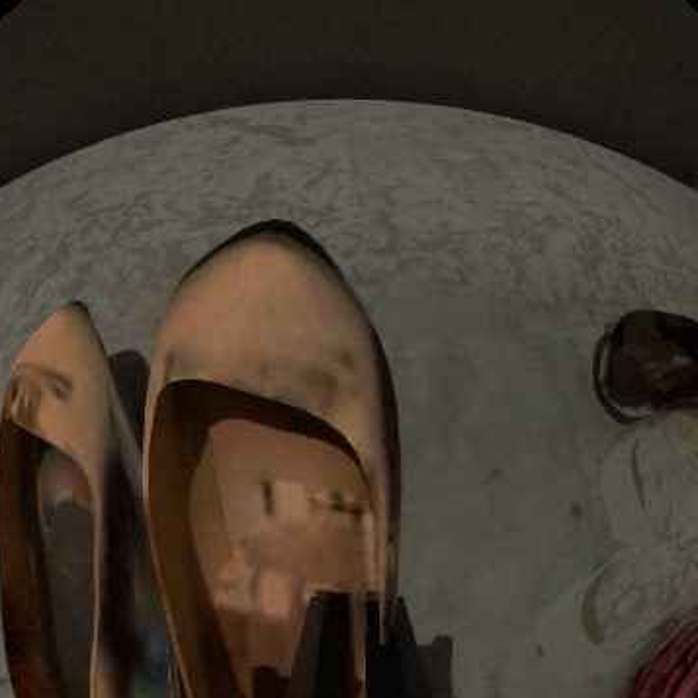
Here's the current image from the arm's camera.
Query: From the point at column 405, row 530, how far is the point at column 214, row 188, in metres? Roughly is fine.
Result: I get 0.24 m.
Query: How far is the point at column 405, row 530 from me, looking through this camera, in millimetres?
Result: Looks like 143 mm.
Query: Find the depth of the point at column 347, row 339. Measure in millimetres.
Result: That's 92 mm.
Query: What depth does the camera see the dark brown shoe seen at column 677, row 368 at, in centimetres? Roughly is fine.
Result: 16 cm, roughly.
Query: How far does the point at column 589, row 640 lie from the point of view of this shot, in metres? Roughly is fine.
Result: Looks like 0.12 m.
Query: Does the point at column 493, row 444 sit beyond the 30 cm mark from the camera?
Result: No.
